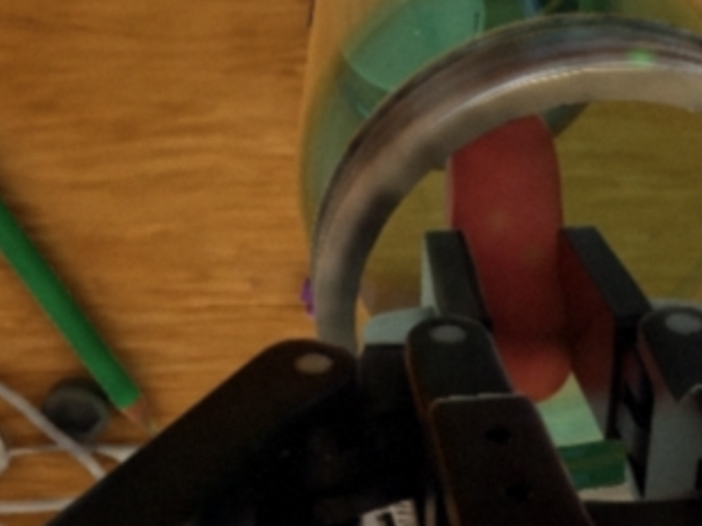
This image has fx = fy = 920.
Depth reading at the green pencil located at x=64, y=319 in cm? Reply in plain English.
I'd say 33.4 centimeters.
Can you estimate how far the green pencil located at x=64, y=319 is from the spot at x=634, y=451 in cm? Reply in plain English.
I get 24.8 centimeters.
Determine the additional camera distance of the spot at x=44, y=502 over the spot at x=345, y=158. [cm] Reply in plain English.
Around 19.6 centimeters, I think.
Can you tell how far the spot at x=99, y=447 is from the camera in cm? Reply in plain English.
Roughly 37.1 centimeters from the viewpoint.
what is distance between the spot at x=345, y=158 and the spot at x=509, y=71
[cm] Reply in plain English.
Roughly 3.2 centimeters in a straight line.
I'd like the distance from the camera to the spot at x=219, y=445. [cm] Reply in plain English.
Its depth is about 10.4 centimeters.
